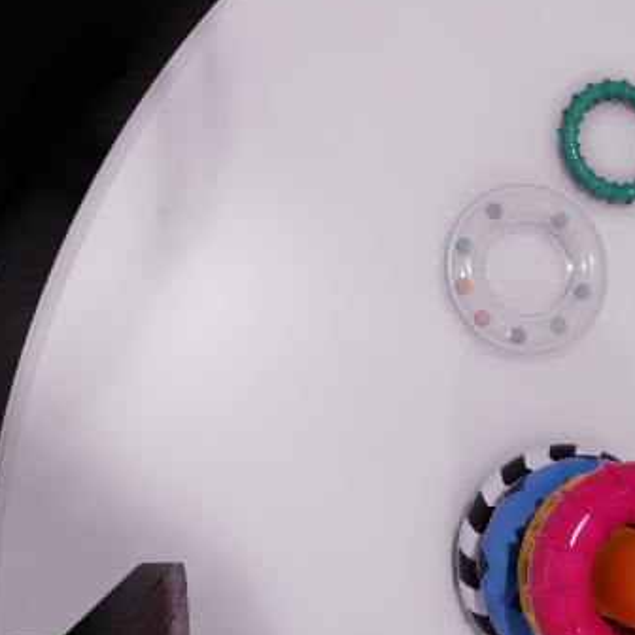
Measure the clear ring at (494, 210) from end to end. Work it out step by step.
Real span: about 8.2 cm
Opposite edges: (526, 181), (526, 357)
Apparent span = 357 - 181 = 176 px
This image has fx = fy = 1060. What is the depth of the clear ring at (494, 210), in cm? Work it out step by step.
Depth = focal length * real span / apparent span = 1060 * 8.2 / 176 = 49.4 cm
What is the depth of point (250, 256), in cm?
47.6
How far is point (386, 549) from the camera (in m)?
0.48
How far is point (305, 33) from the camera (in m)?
0.49
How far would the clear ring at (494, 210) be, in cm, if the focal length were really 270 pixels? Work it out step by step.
Depth = focal length * real span / apparent span = 270 * 8.2 / 176 = 12.6 cm
